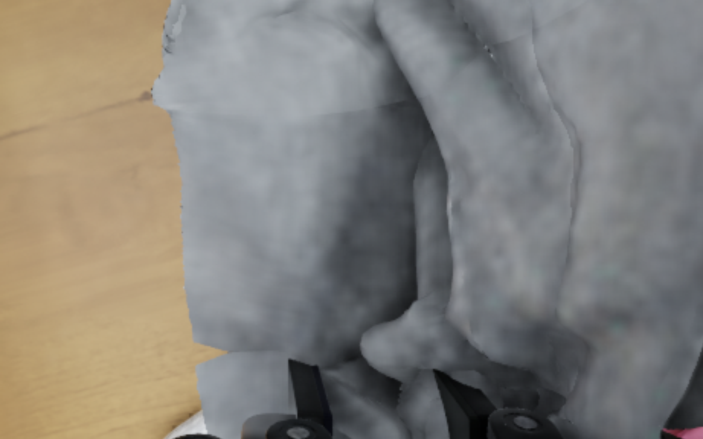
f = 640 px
Estimate the distance between the camera and the spot at (x=162, y=159). Answer in m.

0.285 m.

What's the range from the camera to the spot at (x=44, y=427) (m)?

0.296 m.

Does the spot at (x=455, y=247) appear deeper in the image than the spot at (x=622, y=395)? Return a boolean.

True

depth of the spot at (x=128, y=374)
Answer in m.

0.298 m.

What is the distance between the camera and the spot at (x=133, y=269) (m)?

0.291 m.

How far from the camera would you say the spot at (x=19, y=35) is (m)?

0.266 m.

What's the length of the vector from the spot at (x=19, y=35) to the spot at (x=128, y=374) (m)?

0.164 m.

